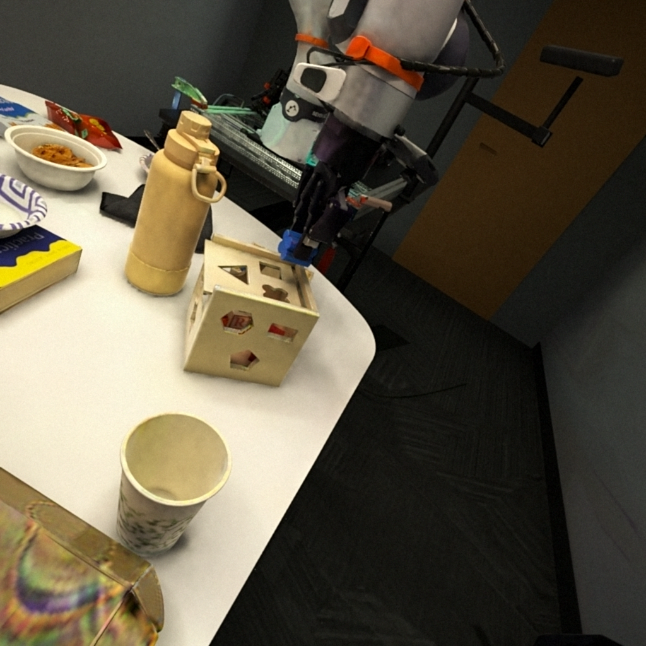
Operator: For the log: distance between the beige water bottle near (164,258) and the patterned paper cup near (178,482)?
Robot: 13.4 inches
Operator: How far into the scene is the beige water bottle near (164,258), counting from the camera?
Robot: 25.0 inches
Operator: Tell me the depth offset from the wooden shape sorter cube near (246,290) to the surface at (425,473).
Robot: 46.7 inches
